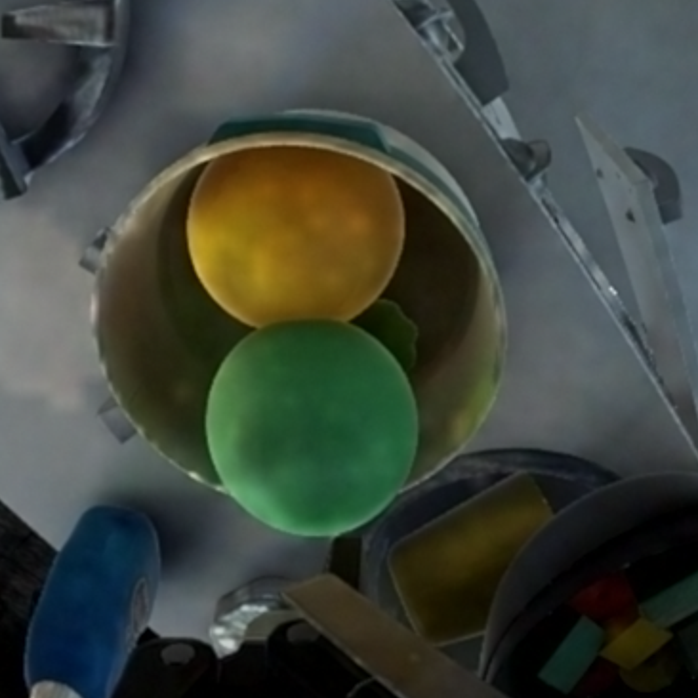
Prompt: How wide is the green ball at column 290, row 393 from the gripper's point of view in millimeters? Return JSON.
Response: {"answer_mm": 59}

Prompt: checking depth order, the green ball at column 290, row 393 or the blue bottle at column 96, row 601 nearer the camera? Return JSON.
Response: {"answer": "green ball"}

